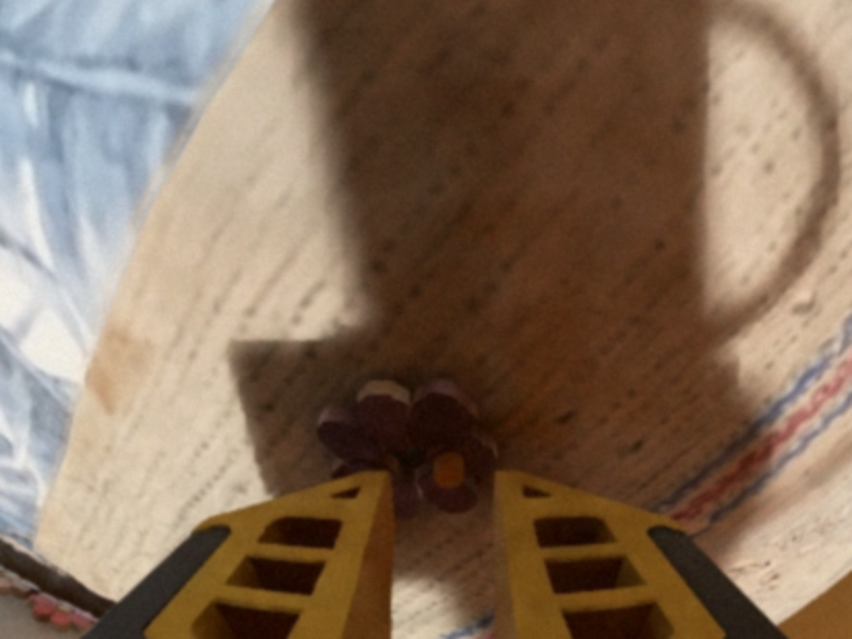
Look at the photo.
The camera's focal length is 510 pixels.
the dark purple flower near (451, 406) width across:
0.5 inches.
